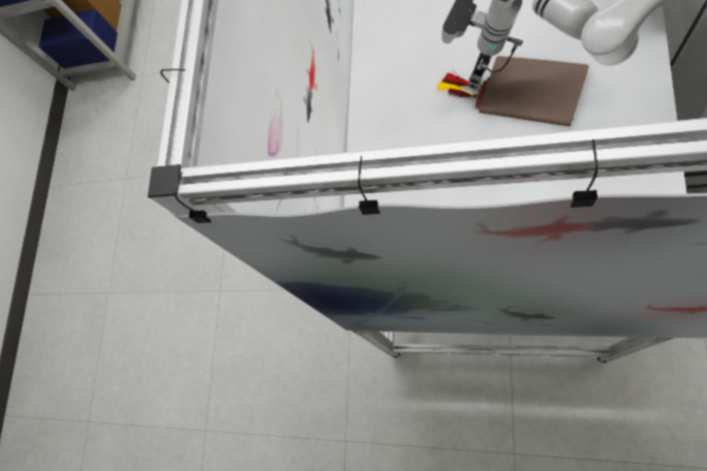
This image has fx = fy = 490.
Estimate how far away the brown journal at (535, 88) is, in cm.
112.4
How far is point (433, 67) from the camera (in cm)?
127.5
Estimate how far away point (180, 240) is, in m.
2.292
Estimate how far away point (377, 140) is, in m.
1.272
